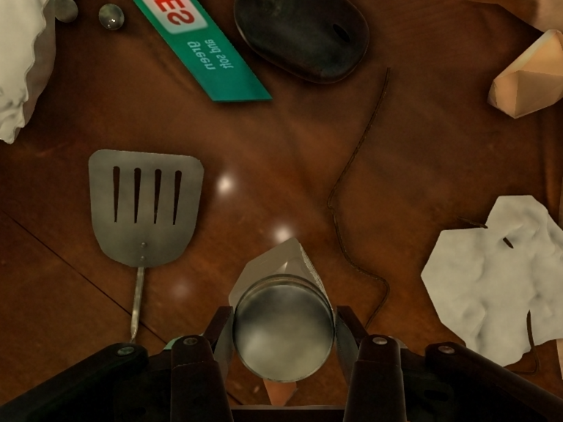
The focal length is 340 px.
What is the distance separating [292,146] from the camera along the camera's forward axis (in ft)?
0.81

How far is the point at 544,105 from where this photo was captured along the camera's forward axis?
0.22 meters

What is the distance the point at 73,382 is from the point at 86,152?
20.6 cm

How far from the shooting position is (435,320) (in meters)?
0.26

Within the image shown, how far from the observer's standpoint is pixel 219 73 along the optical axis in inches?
9.20

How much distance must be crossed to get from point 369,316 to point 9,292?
0.895ft

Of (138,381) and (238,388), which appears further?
(238,388)

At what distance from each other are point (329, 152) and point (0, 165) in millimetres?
242

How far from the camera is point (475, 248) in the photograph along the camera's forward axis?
0.23 metres

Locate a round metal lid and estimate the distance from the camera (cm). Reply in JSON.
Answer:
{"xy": [300, 335], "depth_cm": 14.0}

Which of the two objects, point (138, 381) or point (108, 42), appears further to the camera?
point (108, 42)

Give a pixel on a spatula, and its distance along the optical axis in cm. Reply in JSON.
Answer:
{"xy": [141, 253], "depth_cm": 24.5}

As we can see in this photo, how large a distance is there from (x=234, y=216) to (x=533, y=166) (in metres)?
0.22

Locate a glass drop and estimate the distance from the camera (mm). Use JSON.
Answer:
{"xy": [115, 16], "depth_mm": 235}

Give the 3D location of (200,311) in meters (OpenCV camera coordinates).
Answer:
(-0.061, 0.076, 0.257)

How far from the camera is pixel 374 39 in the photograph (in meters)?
0.24

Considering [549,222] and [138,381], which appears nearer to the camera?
[138,381]

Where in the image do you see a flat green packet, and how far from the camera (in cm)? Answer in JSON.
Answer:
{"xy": [220, 55], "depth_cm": 23.3}

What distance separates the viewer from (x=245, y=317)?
0.458ft

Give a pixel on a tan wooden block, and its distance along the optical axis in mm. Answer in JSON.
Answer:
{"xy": [532, 75], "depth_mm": 215}

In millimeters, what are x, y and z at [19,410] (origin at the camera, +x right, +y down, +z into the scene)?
(-57, 44, 74)

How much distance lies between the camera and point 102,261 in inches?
10.00

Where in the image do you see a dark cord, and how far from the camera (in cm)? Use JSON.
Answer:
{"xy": [357, 148], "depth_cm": 24.6}
